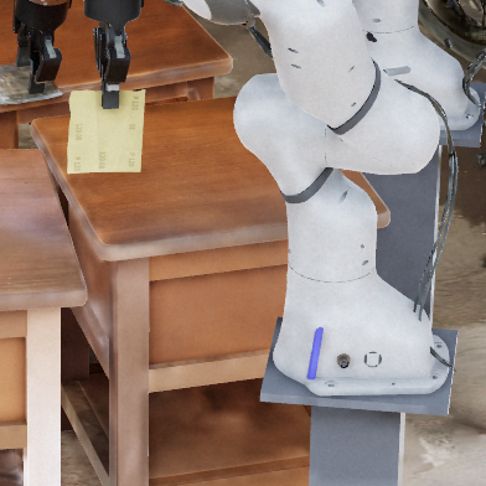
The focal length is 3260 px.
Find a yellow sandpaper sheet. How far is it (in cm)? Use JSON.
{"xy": [120, 148], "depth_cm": 436.0}
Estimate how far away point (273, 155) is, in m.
4.01
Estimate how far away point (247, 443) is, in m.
4.59
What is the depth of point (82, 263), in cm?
457.2
